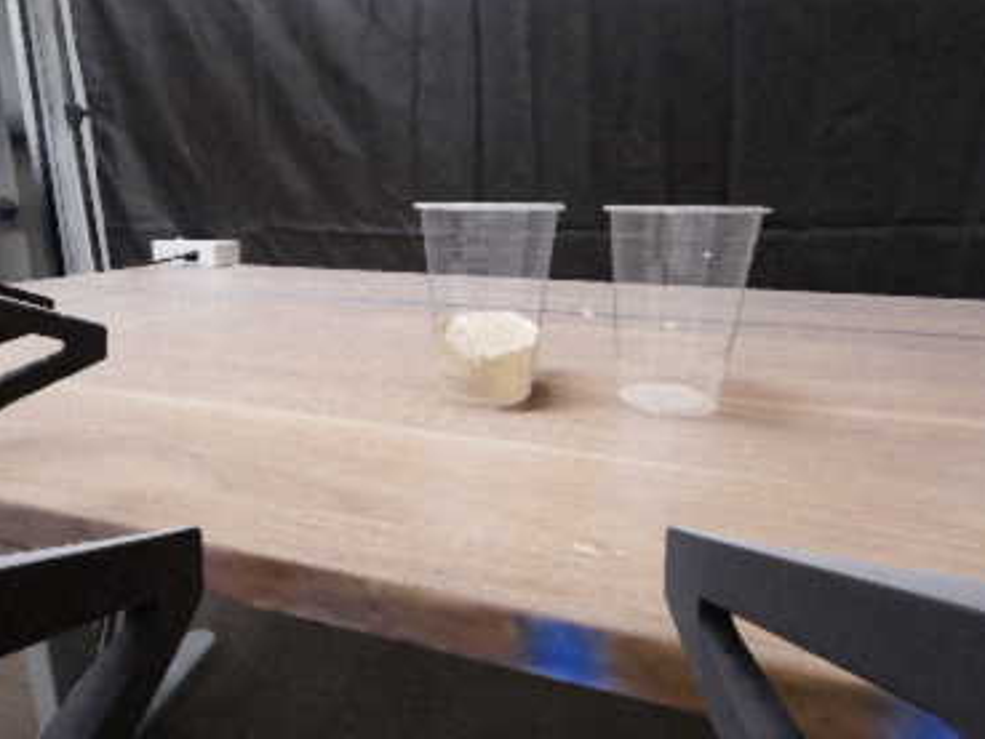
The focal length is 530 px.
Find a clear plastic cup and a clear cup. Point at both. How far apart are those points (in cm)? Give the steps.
Clear plastic cup: at (666, 286), depth ≈ 29.9 cm
Clear cup: at (479, 321), depth ≈ 31.2 cm
Gap in the image plane ≈ 10.7 cm
Depth gap = 31.2 − 29.9 = 1.3 cm
Distance = √(gap in the image plane² + depth gap²) = √(10.7² + 1.3²) = 10.8 cm
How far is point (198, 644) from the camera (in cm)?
116.6
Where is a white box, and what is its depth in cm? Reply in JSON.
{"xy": [190, 257], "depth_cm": 96.1}
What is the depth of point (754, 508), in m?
0.23
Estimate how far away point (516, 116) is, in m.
0.85
